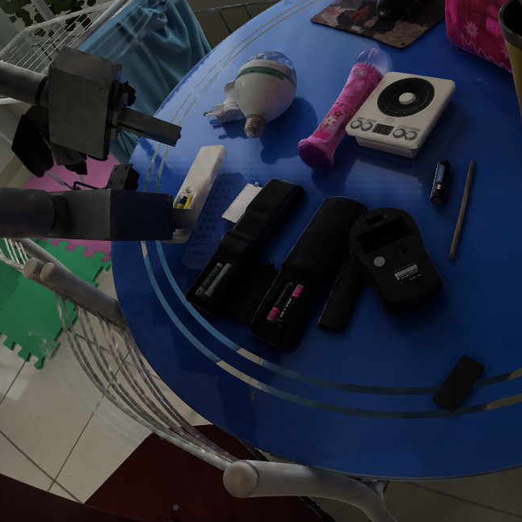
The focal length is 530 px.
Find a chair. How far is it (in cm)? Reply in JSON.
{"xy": [267, 478], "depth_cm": 32.7}
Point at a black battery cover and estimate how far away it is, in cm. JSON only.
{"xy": [351, 288], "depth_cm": 48.6}
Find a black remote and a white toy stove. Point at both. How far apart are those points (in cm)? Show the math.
Black remote: at (313, 273), depth ≈ 50.2 cm
White toy stove: at (402, 98), depth ≈ 59.7 cm
Gap in the image plane ≈ 22.0 cm
Depth gap = 59.7 - 50.2 = 9.5 cm
Distance = sqrt(gap in the image plane^2 + depth gap^2) = sqrt(22.0^2 + 9.5^2) = 24.0 cm
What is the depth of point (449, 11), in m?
0.629
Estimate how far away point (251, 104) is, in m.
0.666
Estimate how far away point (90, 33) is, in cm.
94.3
